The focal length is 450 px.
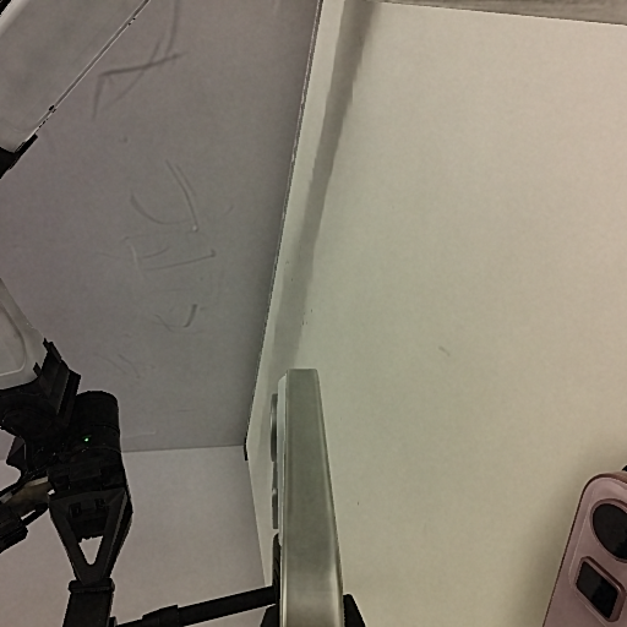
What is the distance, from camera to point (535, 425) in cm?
17.8

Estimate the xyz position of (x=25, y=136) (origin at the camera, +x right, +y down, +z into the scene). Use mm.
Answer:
(-207, -127, 326)

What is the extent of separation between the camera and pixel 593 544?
0.423 feet

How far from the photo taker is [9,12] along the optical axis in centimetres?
29.2

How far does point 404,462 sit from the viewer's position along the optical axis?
0.275 metres

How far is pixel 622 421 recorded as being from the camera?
0.472 ft

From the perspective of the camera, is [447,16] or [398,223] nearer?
[447,16]

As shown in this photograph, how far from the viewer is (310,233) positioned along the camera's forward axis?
477mm

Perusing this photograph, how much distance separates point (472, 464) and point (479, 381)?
4.0 cm

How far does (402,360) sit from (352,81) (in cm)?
24.0

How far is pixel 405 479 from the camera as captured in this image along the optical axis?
274 millimetres

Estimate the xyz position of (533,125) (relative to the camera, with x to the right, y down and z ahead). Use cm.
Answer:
(8.9, -7.6, 18.3)

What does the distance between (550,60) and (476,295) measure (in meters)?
0.098

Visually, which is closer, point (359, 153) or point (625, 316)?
point (625, 316)

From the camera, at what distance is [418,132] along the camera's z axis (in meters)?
0.270

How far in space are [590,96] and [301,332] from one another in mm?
371

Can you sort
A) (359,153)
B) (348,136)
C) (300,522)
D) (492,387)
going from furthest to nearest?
(348,136)
(359,153)
(492,387)
(300,522)
